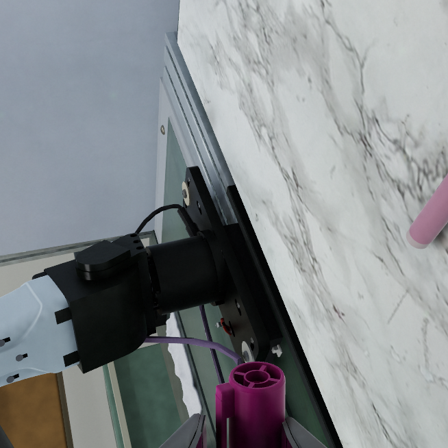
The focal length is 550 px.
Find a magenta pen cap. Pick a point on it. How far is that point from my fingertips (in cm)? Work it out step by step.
Where the fingertips would meet: pixel (252, 412), depth ≈ 12.4 cm
Magenta pen cap: pixel (244, 394), depth ≈ 11.5 cm
Forward = object depth − fingertip depth = 11.5 − 12.4 = -0.9 cm
Right of the fingertips ≈ -0.2 cm
Down from the fingertips ≈ -0.7 cm
Straight-line distance = √(forward² + right² + down²) = √((-0.9)² + (-0.2)² + (-0.7)²) = 1.2 cm
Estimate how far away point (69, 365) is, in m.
0.422
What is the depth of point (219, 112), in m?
0.486
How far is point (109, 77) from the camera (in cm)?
66.7
